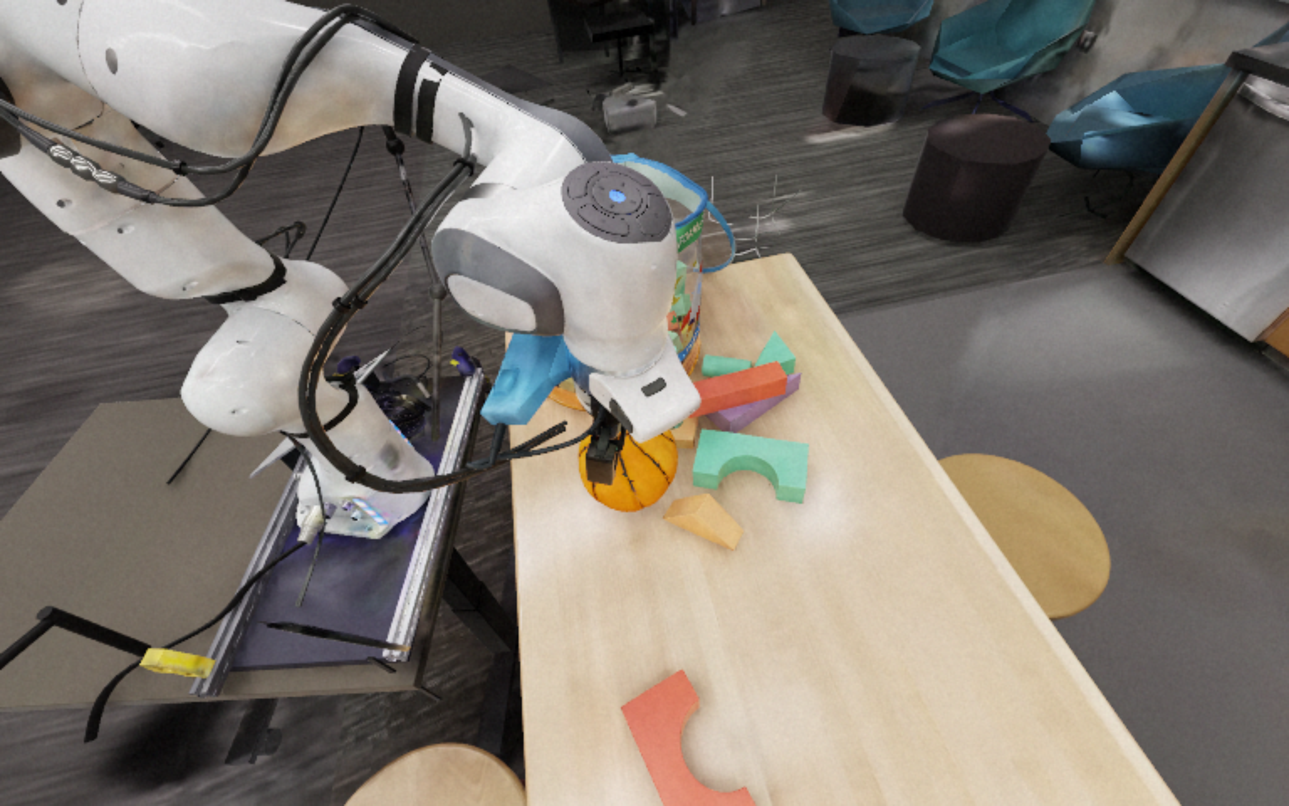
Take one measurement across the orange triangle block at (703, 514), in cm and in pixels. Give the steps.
Physical size ≈ 10.2 cm
Opposite edges: (673, 501), (743, 532)
Apparent size = √((743 − 673)² + (532 − 501)²) = 77 px
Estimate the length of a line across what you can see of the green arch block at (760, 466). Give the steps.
Physical size ≈ 15.1 cm
Opposite edges: (694, 457), (807, 473)
Apparent size = √((807 − 694)² + (473 − 457)²) = 114 px
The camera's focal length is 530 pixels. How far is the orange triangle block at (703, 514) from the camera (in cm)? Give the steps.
Distance from the camera = focal length × physical size ÷ apparent size = 530 × 10.2 ÷ 77 = 70.2 cm
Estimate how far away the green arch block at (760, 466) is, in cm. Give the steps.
Distance from the camera = focal length × physical size ÷ apparent size = 530 × 15.1 ÷ 114 = 70.2 cm
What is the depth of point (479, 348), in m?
2.467
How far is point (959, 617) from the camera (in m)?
0.611
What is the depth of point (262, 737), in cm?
137.3
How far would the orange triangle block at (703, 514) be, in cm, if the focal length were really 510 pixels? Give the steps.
Distance from the camera = focal length × physical size ÷ apparent size = 510 × 10.2 ÷ 77 = 67.6 cm
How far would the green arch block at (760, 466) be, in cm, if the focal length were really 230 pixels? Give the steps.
Distance from the camera = focal length × physical size ÷ apparent size = 230 × 15.1 ÷ 114 = 30.5 cm
